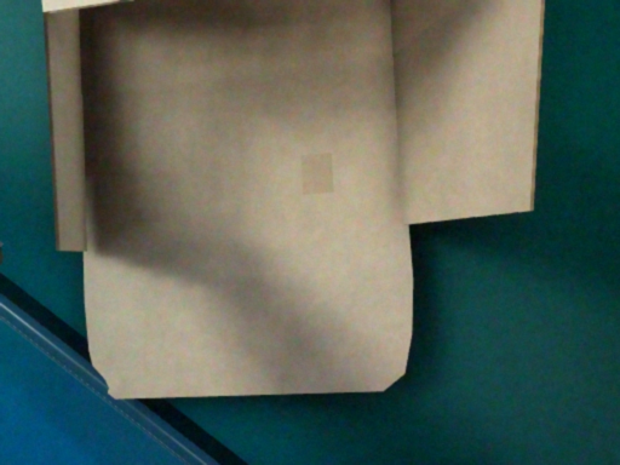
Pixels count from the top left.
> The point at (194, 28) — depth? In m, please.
0.118
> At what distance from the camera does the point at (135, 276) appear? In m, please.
0.116
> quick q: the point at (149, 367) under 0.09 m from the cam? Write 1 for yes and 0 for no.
0
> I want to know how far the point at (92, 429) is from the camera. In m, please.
0.116
